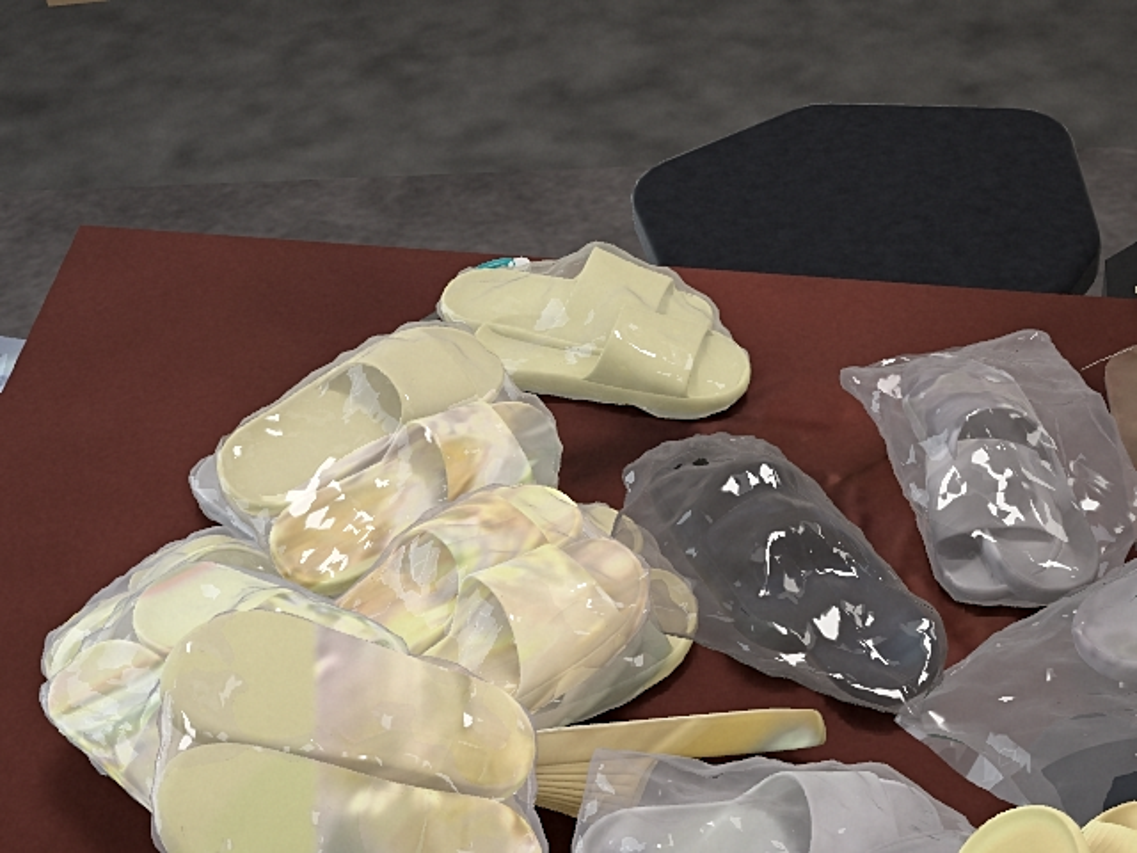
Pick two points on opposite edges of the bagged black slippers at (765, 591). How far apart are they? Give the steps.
Physical size ≈ 15.1 cm
Edge pixels: (707, 646), (845, 518)
Size in the image = √((845 - 707)² + (646 - 518)²) = 188 px
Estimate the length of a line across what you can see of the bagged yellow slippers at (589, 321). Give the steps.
Physical size ≈ 30.0 cm
Edge pixels: (442, 293), (747, 352)
Size in the image = √((747 - 442)² + (352 - 293)²) = 311 px
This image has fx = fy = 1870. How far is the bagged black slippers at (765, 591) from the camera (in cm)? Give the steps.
Depth = focal length × physical size / size in the image = 1870 × 15.1 / 188 = 150.2 cm
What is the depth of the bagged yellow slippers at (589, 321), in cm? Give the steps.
Depth = focal length × physical size / size in the image = 1870 × 30.0 / 311 = 180.4 cm
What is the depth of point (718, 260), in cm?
198.6
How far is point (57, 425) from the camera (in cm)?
175.0
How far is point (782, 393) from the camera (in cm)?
167.2
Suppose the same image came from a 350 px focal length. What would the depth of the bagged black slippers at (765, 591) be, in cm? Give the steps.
Depth = focal length × physical size / size in the image = 350 × 15.1 / 188 = 28.1 cm
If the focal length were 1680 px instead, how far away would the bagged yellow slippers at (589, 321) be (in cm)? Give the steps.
Depth = focal length × physical size / size in the image = 1680 × 30.0 / 311 = 162.1 cm
